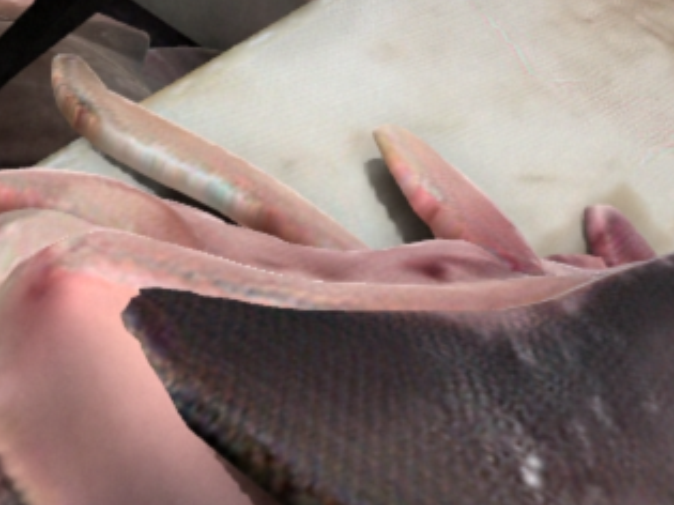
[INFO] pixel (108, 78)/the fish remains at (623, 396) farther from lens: pixel (108, 78)
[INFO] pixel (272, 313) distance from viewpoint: 12 cm
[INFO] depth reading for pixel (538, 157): 23 cm
